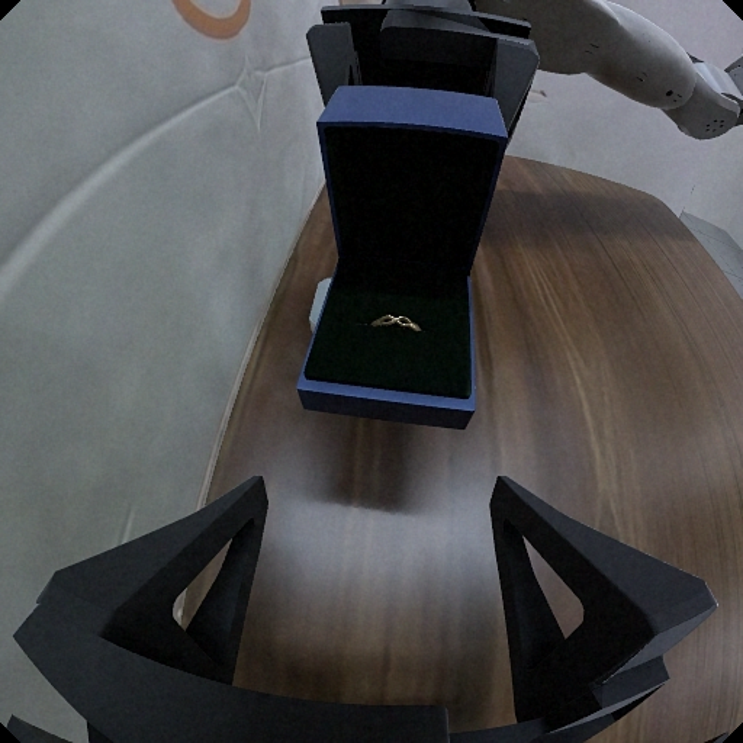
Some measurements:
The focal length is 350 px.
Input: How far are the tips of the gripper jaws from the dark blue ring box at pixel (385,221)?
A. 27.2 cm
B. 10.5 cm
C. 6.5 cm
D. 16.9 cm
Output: B
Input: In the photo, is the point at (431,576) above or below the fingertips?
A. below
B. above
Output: A
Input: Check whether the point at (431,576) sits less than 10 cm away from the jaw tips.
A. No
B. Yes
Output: B
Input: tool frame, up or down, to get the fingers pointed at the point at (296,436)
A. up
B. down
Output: B
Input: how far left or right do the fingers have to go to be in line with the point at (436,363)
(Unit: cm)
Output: 1.8 cm to the right
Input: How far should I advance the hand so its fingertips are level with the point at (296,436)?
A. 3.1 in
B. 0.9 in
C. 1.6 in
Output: A
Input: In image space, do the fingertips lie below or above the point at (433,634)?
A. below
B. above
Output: B
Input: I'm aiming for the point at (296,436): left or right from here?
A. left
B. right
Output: A
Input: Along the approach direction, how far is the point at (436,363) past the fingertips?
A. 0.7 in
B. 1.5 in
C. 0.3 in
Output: A
